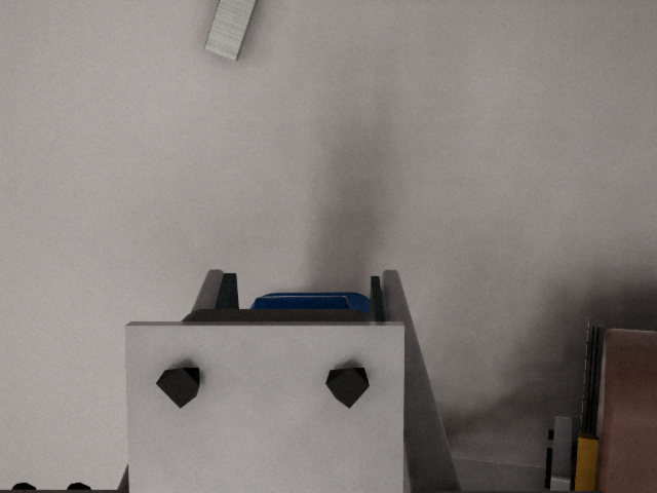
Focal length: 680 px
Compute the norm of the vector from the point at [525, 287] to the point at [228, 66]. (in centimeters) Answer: 14.3 cm
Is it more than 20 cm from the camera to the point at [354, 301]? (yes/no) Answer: yes
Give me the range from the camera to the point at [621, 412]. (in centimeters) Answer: 20.5 cm
